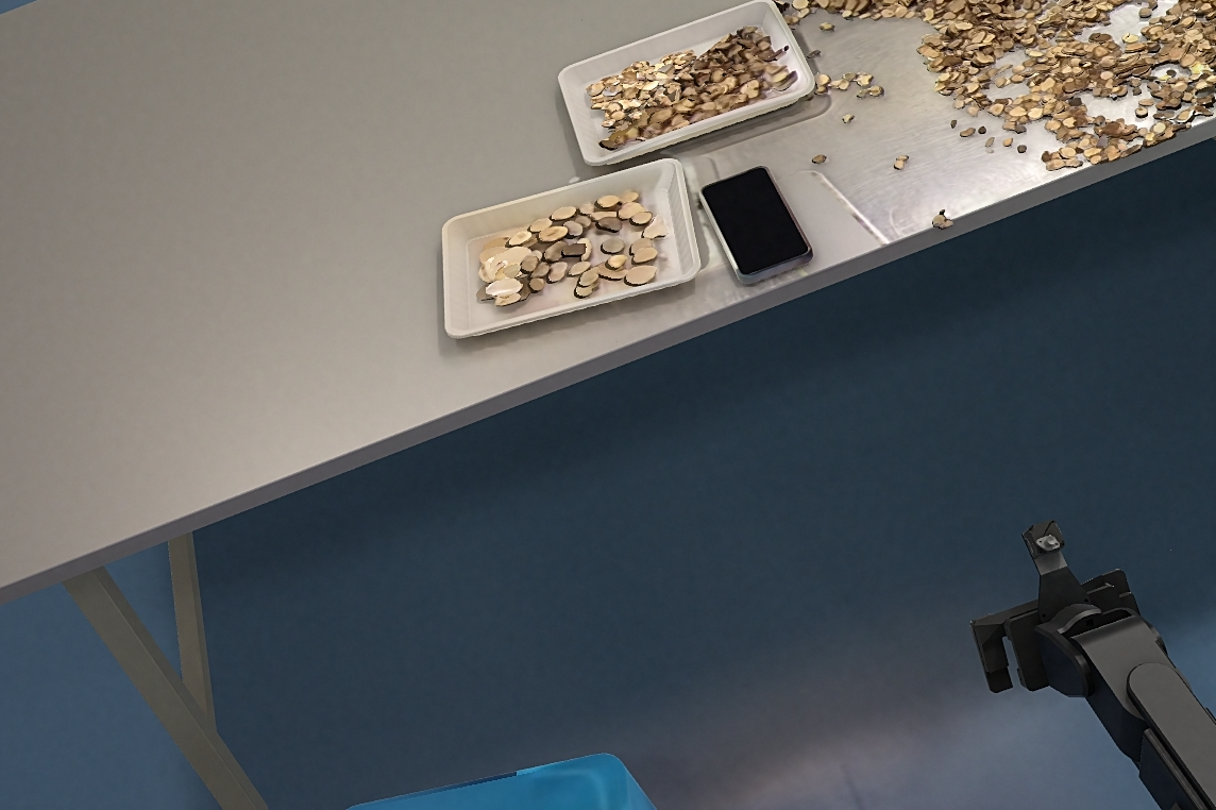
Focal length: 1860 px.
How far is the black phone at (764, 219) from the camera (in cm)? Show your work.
Physical span: about 8.2 cm
Edge pixels: (720, 241), (790, 207)
Apparent span = sqrt((790 - 720)^2 + (241 - 207)^2) = 78 px
Depth = focal length * physical span / apparent span = 1860 * 8.2 / 78 = 195.5 cm
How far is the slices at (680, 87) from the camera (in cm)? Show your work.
Physical span: about 21.7 cm
Edge pixels: (605, 113), (786, 52)
Apparent span = sqrt((786 - 605)^2 + (113 - 52)^2) = 191 px
Depth = focal length * physical span / apparent span = 1860 * 21.7 / 191 = 211.3 cm
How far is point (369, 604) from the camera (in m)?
2.740
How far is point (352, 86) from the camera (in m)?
2.362
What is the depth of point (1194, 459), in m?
2.505
